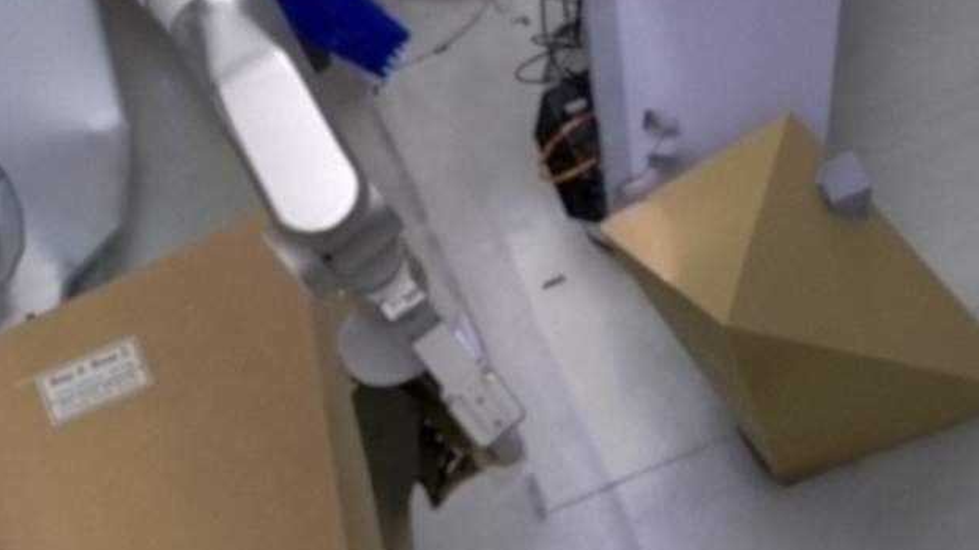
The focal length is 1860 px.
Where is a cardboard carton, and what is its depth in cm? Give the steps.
Location: (891, 353)
Edges: (711, 386), (908, 244)
Apparent size = sqrt((908 - 711)**2 + (386 - 244)**2) = 243 px
Physical size ~ 22.9 cm
Depth = focal length * physical size / apparent size = 1860 * 22.9 / 243 = 175.3 cm
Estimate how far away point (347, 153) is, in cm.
118.1
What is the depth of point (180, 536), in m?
1.59
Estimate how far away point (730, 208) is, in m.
1.60
